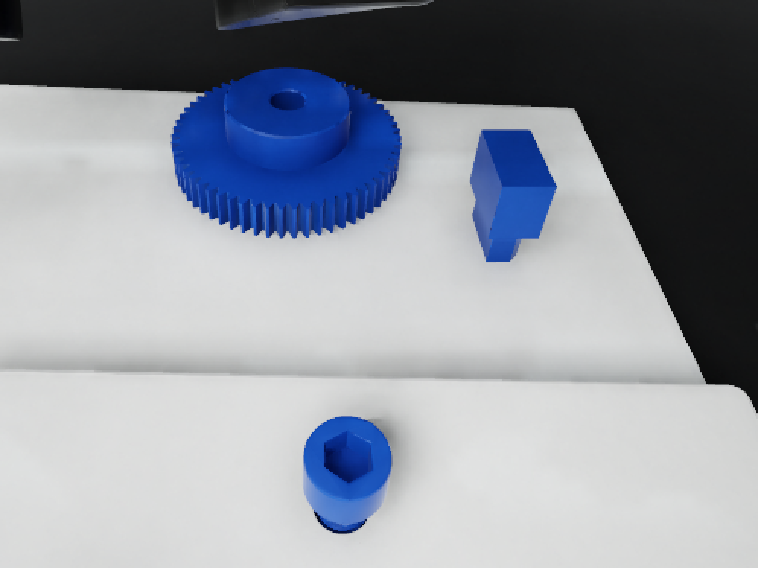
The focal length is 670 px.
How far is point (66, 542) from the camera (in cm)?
9.7
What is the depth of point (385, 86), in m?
0.233
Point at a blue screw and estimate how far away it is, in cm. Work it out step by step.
Pixel: (347, 471)
Endpoints: (302, 475), (390, 475)
Span in the image = 390 - 302 = 88 px
Physical span ≈ 1.2 cm
Distance = focal length * physical span / span in the image = 670 * 1.2 / 88 = 9.1 cm
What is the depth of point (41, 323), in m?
0.142
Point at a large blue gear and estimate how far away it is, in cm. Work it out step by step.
Pixel: (267, 156)
Endpoints: (173, 165), (401, 140)
Span in the image = sqrt((401 - 173)^2 + (165 - 140)^2) = 229 px
Physical span ≈ 6.1 cm
Distance = focal length * physical span / span in the image = 670 * 6.1 / 229 = 17.8 cm
